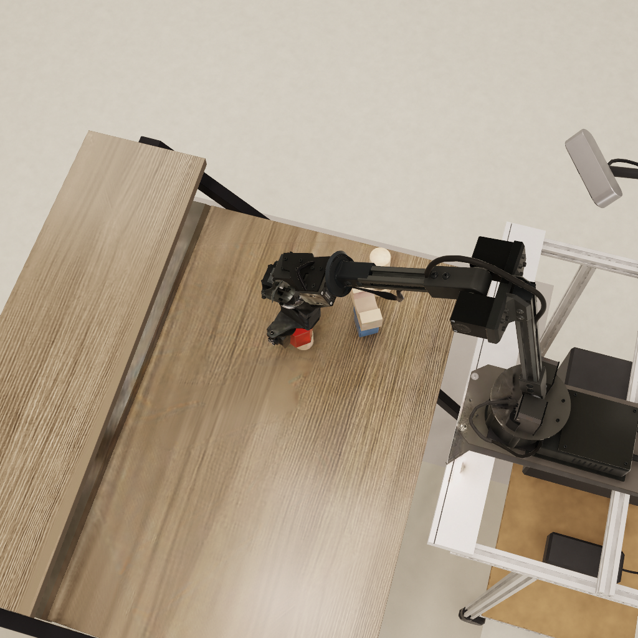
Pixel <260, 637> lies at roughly 110.4 cm from the camera.
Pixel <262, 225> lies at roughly 134.2 cm from the camera.
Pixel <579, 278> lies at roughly 139.1 cm from the camera.
